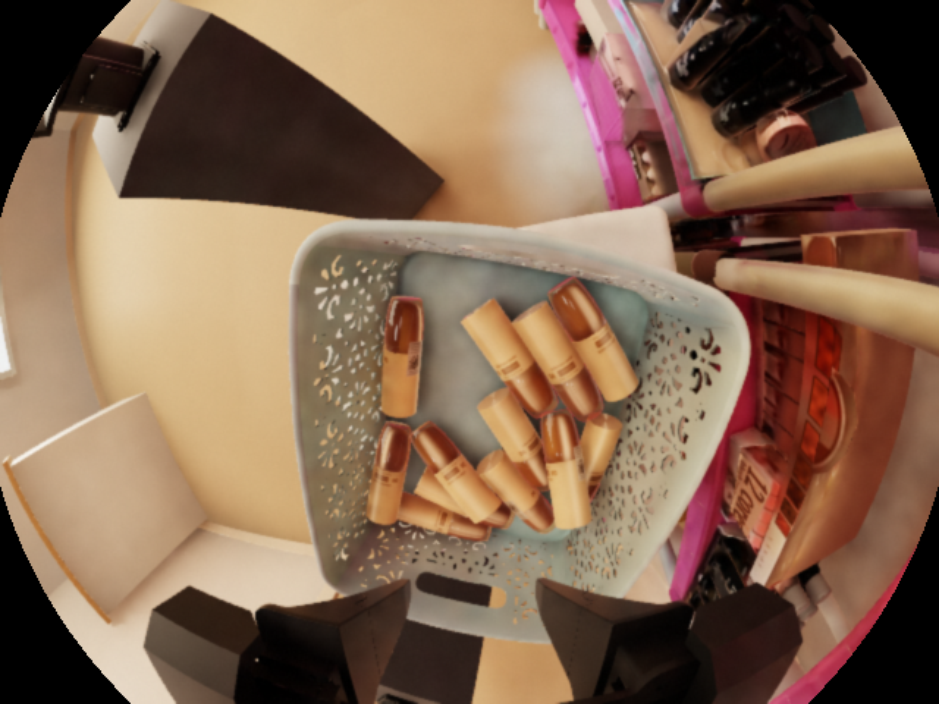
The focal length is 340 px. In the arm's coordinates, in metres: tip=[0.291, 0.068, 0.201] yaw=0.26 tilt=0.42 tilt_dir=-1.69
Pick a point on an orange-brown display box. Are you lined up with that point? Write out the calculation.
Orange-brown display box: at (829, 405)
Spot straight below the gripper: (500, 439)
Error right in the image ~ 0.254 m
Error up in the image ~ 0.064 m
Image right, in the arm's axes = (cos(yaw), sin(yaw)) = (cos(0.26), sin(0.26)) = (0.966, 0.257)
Image up, in the arm's axes = (-sin(yaw), cos(yaw)) = (-0.257, 0.966)
Move = error right * image right + error up * image up = 0.254 * (0.966, 0.257) + 0.064 * (-0.257, 0.966) = (0.229, 0.127) m
New position = tip + move = (0.291, 0.068) + (0.229, 0.127) = (0.520, 0.195) m
Length of the move = sqrt(0.229**2 + 0.127**2) = 0.262 m
Lined up (within 0.02 m)? 0.262 >= 0.02, so no
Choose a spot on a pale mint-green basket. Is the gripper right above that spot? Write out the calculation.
Pale mint-green basket: at (509, 282)
Spot straight below the gripper: (500, 439)
Error right in the image ~ 0.003 m
Error up in the image ~ 0.123 m
Image right, in the arm's axes = (cos(yaw), sin(yaw)) = (cos(0.26), sin(0.26)) = (0.966, 0.257)
Image up, in the arm's axes = (-sin(yaw), cos(yaw)) = (-0.257, 0.966)
Move = error right * image right + error up * image up = 0.003 * (0.966, 0.257) + 0.123 * (-0.257, 0.966) = (-0.029, 0.120) m
New position = tip + move = (0.291, 0.068) + (-0.029, 0.120) = (0.262, 0.188) m
Length of the move = sqrt((-0.029)**2 + 0.120**2) = 0.123 m
Lined up (within 0.02 m)? 0.123 >= 0.02, so no
